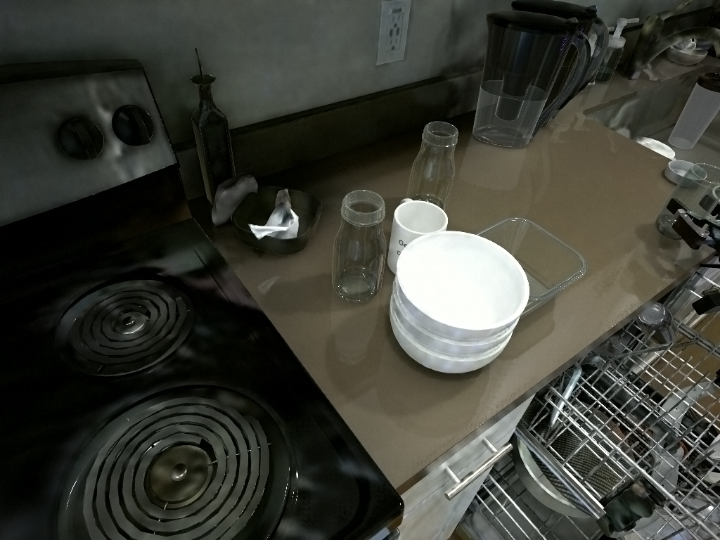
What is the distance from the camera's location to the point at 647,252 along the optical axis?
0.850 metres

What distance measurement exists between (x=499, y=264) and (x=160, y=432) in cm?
46.5

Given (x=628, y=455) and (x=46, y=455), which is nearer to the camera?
(x=46, y=455)

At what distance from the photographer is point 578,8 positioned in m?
1.001

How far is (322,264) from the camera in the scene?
0.775 m

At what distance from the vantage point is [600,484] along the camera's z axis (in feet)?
3.439

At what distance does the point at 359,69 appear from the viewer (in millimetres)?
943

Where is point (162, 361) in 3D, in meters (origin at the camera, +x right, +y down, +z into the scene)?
(-0.256, 0.118, 0.618)

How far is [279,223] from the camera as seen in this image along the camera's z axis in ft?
2.524

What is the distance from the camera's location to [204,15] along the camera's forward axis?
714 millimetres

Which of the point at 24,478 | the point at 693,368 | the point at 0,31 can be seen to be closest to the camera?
the point at 24,478

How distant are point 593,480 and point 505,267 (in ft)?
2.323

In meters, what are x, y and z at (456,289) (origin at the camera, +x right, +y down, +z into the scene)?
(0.131, 0.026, 0.648)

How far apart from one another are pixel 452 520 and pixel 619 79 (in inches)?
51.41

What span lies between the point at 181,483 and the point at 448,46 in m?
0.977

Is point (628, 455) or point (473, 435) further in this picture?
point (628, 455)

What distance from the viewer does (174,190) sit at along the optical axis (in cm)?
78.1
